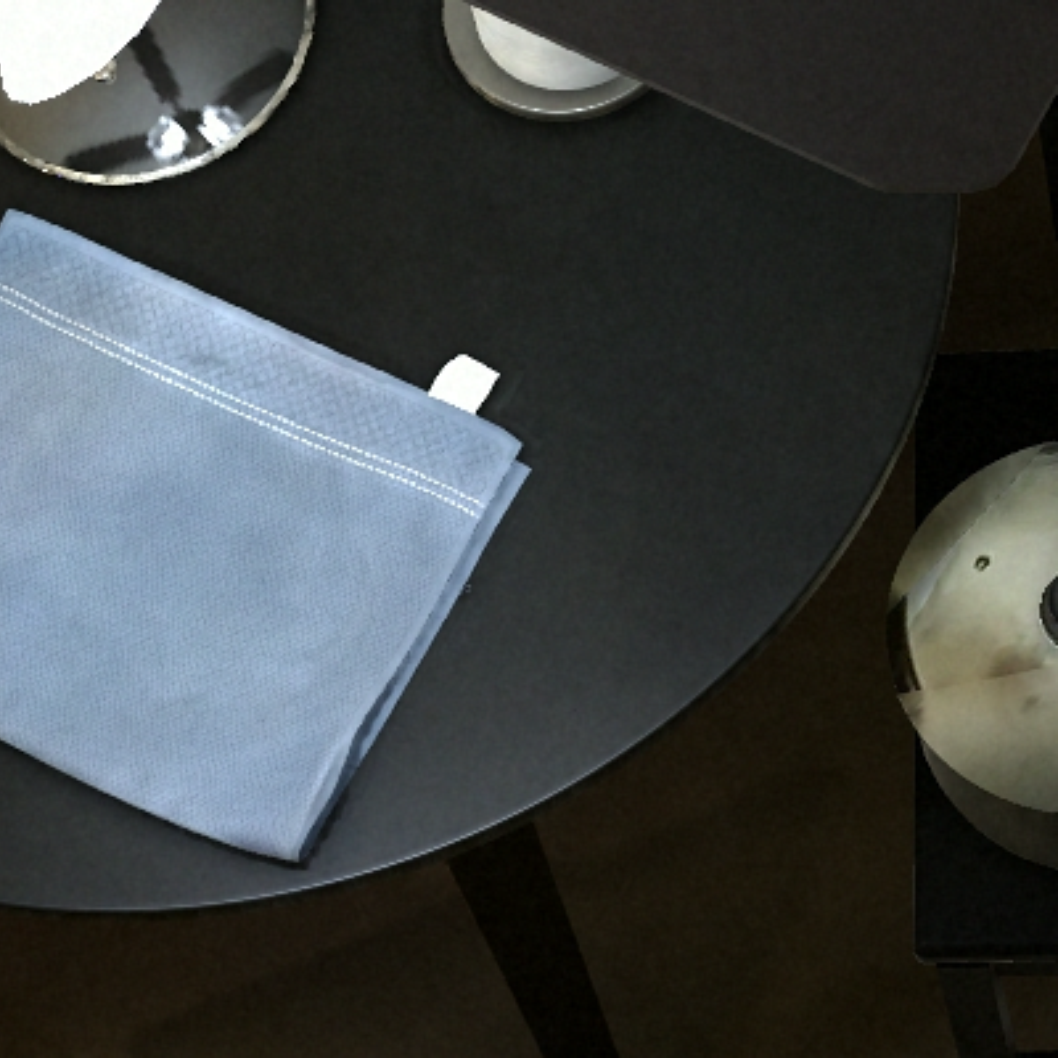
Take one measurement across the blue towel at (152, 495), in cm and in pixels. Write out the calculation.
True span ≈ 33.7 cm
Opposite edges: (21, 748), (249, 312)
Apparent span = sqrt((249 - 21)^2 + (748 - 312)^2) = 492 px
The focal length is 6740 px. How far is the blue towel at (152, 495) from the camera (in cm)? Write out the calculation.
Distance from the camera = focal length * true span / apparent span = 6740 * 33.7 / 492 = 461.7 cm
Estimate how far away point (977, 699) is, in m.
4.438
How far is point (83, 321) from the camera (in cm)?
450.9
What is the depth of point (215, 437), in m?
4.456
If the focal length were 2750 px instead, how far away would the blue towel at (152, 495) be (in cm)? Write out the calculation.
Distance from the camera = focal length * true span / apparent span = 2750 * 33.7 / 492 = 188.4 cm
